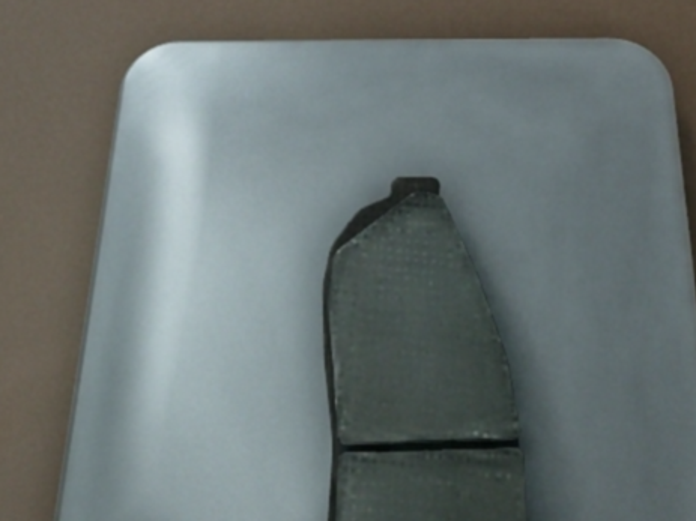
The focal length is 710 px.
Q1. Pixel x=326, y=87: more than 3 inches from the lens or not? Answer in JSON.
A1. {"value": true}

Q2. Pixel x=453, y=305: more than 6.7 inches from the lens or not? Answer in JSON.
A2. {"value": false}

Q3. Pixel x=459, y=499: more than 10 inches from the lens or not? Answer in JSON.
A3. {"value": false}

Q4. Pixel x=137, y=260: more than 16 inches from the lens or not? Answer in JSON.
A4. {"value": false}

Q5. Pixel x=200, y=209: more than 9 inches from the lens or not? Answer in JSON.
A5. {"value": false}

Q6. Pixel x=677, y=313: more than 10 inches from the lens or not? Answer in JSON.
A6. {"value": false}

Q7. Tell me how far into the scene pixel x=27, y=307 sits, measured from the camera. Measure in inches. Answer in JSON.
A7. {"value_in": 7.2}

